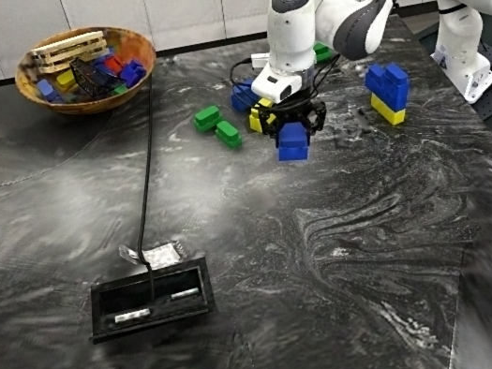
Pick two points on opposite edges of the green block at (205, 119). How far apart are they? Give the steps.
True size ≈ 6.7 cm
Opposite edges: (194, 125), (219, 112)
Size in pixels = sqrt((219 - 194)^2 + (125 - 112)^2) = 28 px
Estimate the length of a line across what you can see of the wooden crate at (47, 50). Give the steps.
True size ≈ 18.5 cm
Opposite edges: (35, 63), (105, 40)
Size in pixels = sqrt((105 - 35)^2 + (63 - 40)^2) = 74 px
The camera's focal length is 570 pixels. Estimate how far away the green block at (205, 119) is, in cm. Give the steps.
Depth = focal length * true size / size in pixels = 570 * 6.7 / 28 = 136.4 cm
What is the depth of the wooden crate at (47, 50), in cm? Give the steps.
Depth = focal length * true size / size in pixels = 570 * 18.5 / 74 = 142.5 cm
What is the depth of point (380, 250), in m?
1.13
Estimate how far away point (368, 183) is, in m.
1.26
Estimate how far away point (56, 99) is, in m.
1.42
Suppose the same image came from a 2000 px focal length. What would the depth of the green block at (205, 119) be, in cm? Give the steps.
Depth = focal length * true size / size in pixels = 2000 * 6.7 / 28 = 478.6 cm
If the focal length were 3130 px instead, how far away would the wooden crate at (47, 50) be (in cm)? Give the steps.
Depth = focal length * true size / size in pixels = 3130 * 18.5 / 74 = 782.5 cm
